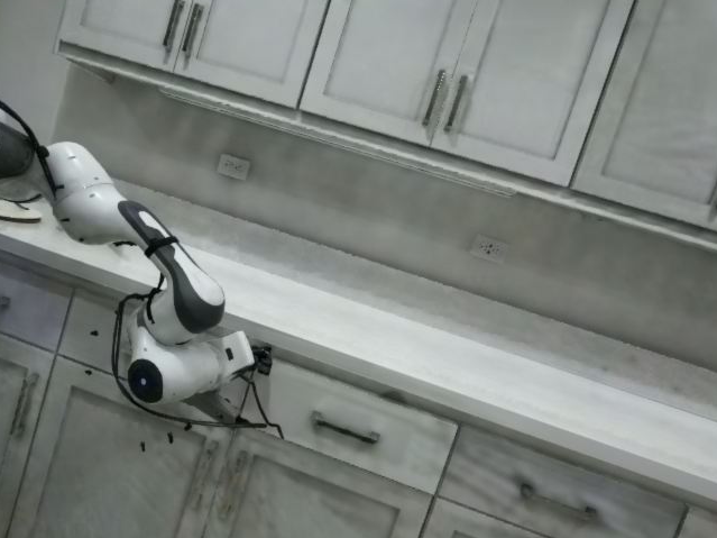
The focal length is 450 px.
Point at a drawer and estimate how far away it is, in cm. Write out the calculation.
Position in the image: (310, 406)
Edges: (335, 458), (360, 388)
Apparent size = √((360 − 335)² + (458 − 388)²) = 74 px
Real size ≈ 16.5 cm
Depth = focal length × real size / apparent size = 450 × 16.5 / 74 = 100.3 cm
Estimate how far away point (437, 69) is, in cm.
124.3
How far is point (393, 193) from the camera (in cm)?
159.1
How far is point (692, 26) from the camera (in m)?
1.168
